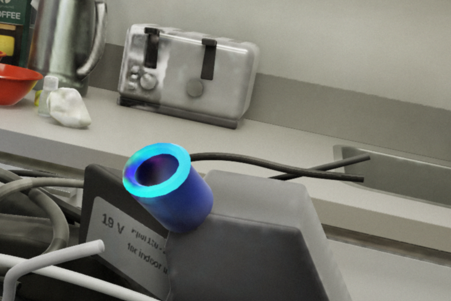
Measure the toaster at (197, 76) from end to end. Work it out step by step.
Actual span ≈ 26.9 cm
Edge pixels: (122, 62), (253, 88)
Span in pixels = √((253 − 122)² + (88 − 62)²) = 134 px
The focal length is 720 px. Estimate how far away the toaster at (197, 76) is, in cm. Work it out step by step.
Depth = focal length × actual span / span in pixels = 720 × 26.9 / 134 = 144.5 cm
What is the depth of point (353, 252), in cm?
104.9
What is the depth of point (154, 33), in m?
1.409
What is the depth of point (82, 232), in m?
0.397
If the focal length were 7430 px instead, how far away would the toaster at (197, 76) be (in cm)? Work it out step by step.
Depth = focal length × actual span / span in pixels = 7430 × 26.9 / 134 = 1491.5 cm
